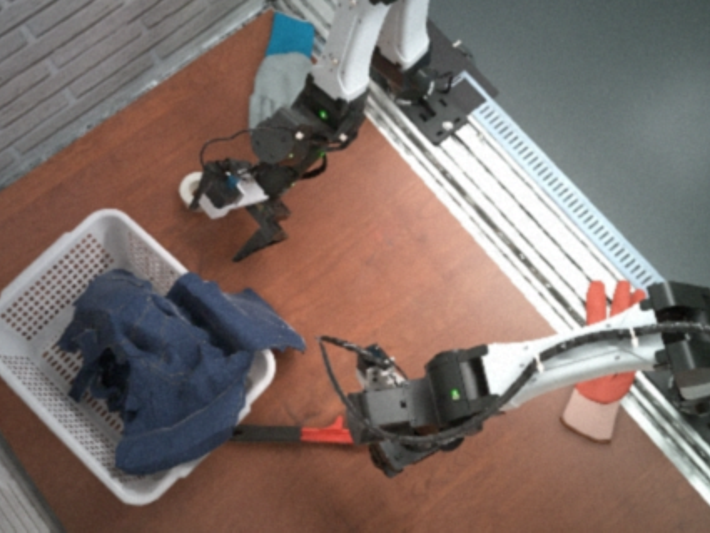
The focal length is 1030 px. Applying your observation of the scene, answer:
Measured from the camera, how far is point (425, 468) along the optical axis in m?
1.404

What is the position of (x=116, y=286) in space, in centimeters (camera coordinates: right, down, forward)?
(-32.0, 2.7, 138.5)

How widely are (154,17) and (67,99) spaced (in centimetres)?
18.4

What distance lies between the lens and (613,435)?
1.408m

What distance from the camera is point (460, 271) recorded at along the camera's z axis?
1494mm

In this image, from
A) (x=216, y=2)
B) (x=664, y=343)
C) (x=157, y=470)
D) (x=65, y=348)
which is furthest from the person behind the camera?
(x=216, y=2)

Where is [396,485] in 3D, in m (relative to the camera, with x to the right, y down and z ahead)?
(0.057, 0.297, 1.398)

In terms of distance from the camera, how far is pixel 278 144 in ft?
4.307

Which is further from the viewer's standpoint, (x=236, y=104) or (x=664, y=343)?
(x=236, y=104)

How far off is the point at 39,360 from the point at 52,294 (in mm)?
99

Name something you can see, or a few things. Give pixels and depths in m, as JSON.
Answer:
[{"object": "red pipe wrench", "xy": [296, 431], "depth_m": 1.410}, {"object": "blue trousers", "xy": [181, 373], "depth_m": 1.351}]

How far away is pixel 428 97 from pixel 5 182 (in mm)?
677

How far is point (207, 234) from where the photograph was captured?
5.016 feet

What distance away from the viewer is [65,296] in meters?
1.472

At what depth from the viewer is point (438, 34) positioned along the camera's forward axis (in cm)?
161.8

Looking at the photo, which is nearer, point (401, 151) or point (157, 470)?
point (157, 470)

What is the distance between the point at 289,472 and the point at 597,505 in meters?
0.417

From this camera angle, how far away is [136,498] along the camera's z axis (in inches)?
51.19
